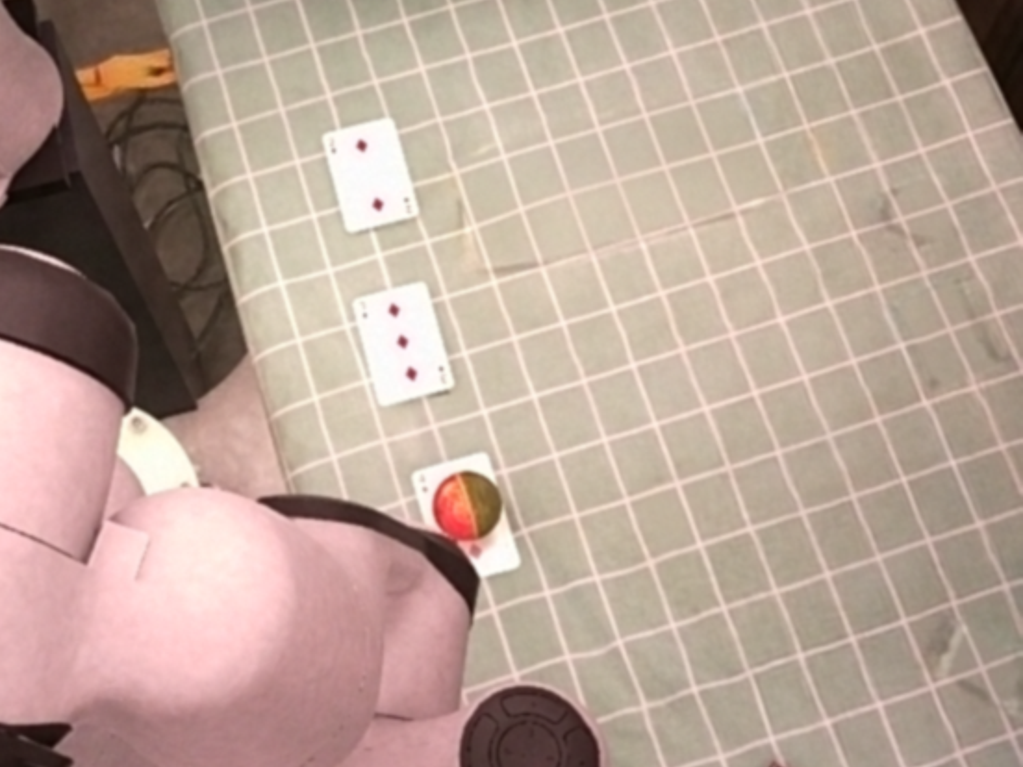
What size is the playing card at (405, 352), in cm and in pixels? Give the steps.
Physical size ≈ 8.5 cm
Edge pixels: (389, 291), (417, 396)
Size in pixels = √((417 − 389)² + (396 − 291)²) = 109 px
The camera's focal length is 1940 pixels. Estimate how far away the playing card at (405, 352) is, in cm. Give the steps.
Distance from the camera = focal length × physical size / size in pixels = 1940 × 8.5 / 109 = 151.3 cm
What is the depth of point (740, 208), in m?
1.470
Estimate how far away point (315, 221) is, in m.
1.484
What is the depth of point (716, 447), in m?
1.396
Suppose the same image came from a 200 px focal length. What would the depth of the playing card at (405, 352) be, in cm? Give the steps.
Distance from the camera = focal length × physical size / size in pixels = 200 × 8.5 / 109 = 15.6 cm
